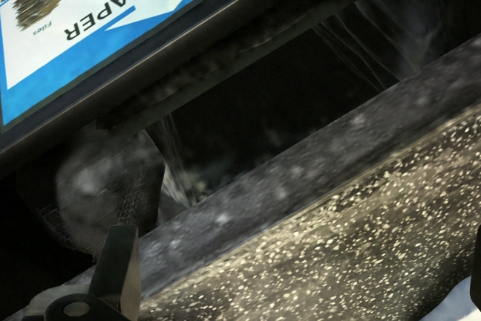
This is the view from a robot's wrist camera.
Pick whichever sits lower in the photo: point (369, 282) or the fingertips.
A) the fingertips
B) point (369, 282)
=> B)
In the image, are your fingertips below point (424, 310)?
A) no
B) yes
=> A)
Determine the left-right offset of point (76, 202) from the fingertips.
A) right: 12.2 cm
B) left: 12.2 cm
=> B)
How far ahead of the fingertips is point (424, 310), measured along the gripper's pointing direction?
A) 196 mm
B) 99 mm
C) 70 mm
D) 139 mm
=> D)
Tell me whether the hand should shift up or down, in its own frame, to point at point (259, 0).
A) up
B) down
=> A)
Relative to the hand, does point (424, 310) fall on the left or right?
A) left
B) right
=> B)
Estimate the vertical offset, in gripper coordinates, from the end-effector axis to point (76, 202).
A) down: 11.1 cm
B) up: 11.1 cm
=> A)
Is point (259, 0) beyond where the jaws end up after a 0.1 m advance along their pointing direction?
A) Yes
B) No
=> A)
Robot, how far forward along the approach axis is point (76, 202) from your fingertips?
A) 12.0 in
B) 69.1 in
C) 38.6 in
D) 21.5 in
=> A)
